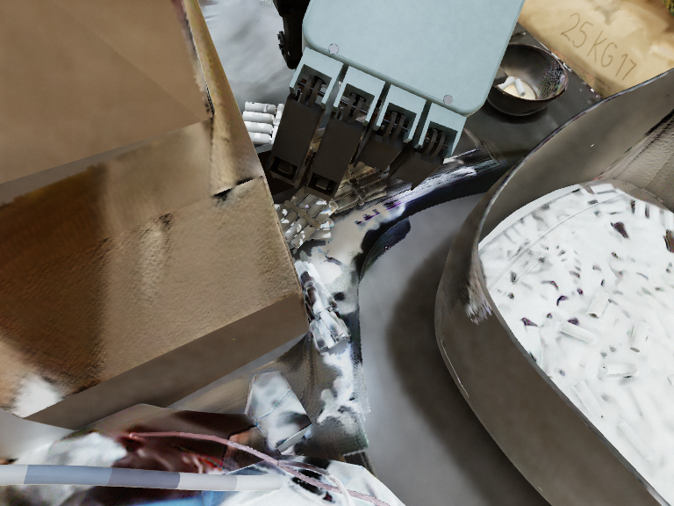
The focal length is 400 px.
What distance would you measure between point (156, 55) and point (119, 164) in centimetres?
5.4

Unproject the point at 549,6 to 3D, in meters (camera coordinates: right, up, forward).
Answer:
(0.321, 0.371, 0.599)

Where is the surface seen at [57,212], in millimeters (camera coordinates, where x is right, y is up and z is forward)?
(-123, 18, 175)

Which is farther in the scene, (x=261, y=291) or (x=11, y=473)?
(x=261, y=291)

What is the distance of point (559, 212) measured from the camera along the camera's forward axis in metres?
0.401

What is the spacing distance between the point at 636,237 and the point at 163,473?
0.451 meters

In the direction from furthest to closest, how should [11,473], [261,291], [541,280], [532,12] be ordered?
[532,12], [541,280], [261,291], [11,473]

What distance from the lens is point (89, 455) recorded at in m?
0.274

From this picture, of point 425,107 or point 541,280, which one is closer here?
point 425,107

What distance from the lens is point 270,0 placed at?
41.6 cm

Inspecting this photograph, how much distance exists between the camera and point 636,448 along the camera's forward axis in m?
0.296

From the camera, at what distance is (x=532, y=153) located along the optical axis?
0.869 feet

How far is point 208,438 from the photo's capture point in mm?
272

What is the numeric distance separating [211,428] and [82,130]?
234 mm

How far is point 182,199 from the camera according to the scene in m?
0.191

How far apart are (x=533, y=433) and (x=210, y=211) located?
22.1 centimetres

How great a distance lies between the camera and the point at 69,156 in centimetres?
16.9

